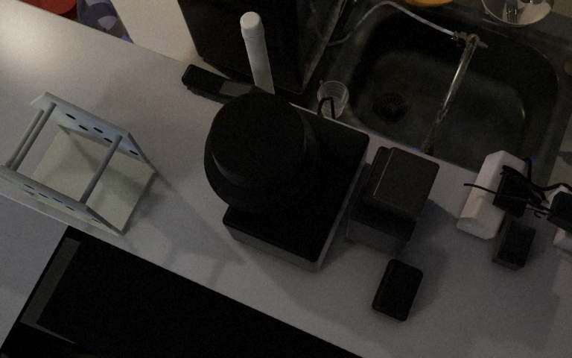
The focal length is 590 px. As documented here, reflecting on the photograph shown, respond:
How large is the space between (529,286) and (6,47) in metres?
1.09

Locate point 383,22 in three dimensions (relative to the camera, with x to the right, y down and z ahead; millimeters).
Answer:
(244, -394, 1492)

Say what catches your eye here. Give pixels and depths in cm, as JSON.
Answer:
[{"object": "small black rounded block", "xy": [399, 292], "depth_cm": 95.2}, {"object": "flat black bar", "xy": [202, 83], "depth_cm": 112.7}, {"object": "black box", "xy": [373, 210], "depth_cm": 90.5}]

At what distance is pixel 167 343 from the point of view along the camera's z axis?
4.414 feet

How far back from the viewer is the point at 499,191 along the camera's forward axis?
3.242ft

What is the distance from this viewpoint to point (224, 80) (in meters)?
1.13

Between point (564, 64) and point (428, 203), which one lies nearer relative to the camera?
point (428, 203)

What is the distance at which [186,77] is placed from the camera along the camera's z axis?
1130 millimetres

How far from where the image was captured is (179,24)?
1494 mm

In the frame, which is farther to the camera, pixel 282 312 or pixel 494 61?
pixel 494 61

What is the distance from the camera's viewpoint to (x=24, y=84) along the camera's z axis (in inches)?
46.29

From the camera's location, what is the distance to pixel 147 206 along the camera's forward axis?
1.08 m

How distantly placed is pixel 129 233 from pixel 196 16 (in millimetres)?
492

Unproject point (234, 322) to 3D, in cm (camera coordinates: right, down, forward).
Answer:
(-11.6, 32.6, 135.2)

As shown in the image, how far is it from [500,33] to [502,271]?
0.69 meters

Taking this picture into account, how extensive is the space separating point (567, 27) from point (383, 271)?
83.8 cm

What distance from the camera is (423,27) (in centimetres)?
154.1

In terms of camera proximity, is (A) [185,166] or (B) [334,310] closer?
(B) [334,310]
